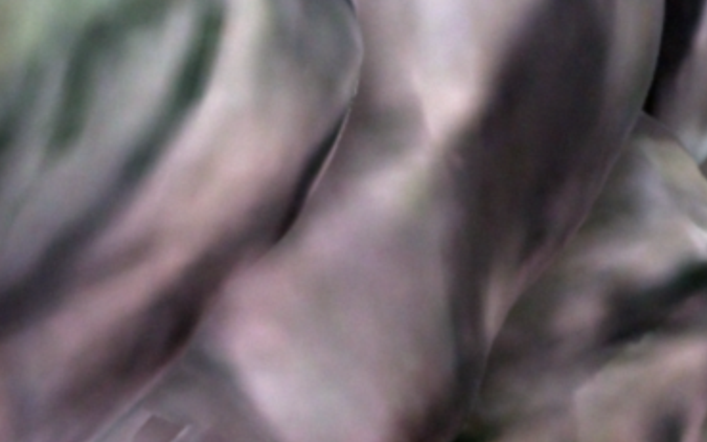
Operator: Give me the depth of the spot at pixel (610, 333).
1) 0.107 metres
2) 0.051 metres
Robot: 1) 0.107 metres
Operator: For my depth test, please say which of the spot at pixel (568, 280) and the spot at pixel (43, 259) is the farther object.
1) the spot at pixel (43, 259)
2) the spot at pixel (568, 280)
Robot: 2) the spot at pixel (568, 280)
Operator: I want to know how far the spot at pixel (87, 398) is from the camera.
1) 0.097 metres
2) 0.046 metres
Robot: 1) 0.097 metres
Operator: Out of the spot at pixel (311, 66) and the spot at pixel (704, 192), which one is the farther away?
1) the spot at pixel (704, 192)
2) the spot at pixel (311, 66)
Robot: 1) the spot at pixel (704, 192)
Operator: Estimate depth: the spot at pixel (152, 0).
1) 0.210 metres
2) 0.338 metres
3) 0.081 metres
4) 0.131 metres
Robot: 3) 0.081 metres
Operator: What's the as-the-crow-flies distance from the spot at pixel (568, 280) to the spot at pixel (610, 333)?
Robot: 0.007 metres
